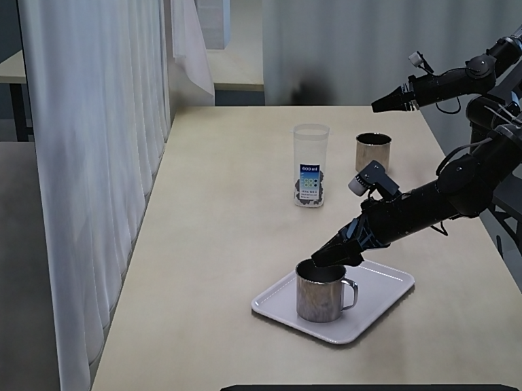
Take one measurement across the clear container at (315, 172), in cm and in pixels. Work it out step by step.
Physical size ≈ 17.8 cm
Edge pixels: (311, 123), (311, 207)
Apparent size = 207 − 123 = 84 px
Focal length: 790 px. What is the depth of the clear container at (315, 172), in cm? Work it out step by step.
Depth = focal length × physical size / apparent size = 790 × 17.8 / 84 = 167.4 cm
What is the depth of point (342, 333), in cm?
127.1
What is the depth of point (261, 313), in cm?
130.9
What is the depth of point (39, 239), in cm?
157.3
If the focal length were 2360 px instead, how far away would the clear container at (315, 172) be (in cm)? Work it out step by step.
Depth = focal length × physical size / apparent size = 2360 × 17.8 / 84 = 500.1 cm
